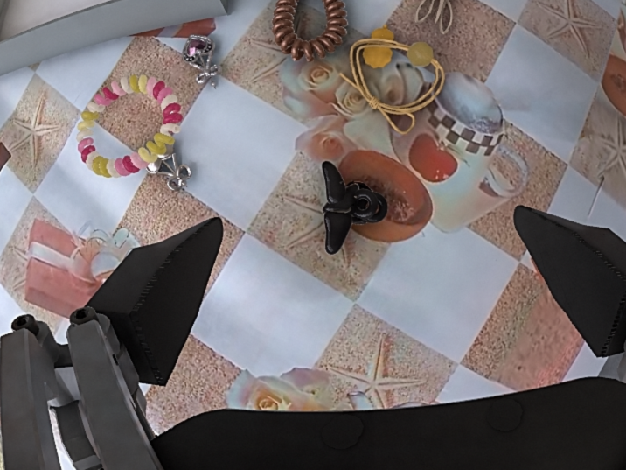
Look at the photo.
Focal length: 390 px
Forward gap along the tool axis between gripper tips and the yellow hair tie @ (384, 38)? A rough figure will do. ~11 centimeters
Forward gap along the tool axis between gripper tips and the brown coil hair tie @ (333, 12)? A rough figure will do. ~10 centimeters
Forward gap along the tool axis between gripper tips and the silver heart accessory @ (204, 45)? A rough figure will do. ~10 centimeters
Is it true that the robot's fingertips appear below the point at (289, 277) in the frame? no
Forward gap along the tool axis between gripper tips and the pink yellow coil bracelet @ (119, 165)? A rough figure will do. ~6 centimeters
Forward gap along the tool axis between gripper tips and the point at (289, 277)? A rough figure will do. ~5 centimeters
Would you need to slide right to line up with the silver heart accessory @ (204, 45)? no
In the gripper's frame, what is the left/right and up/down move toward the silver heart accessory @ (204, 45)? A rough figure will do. left: 9 centimeters, then up: 6 centimeters
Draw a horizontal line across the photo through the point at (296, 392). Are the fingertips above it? yes
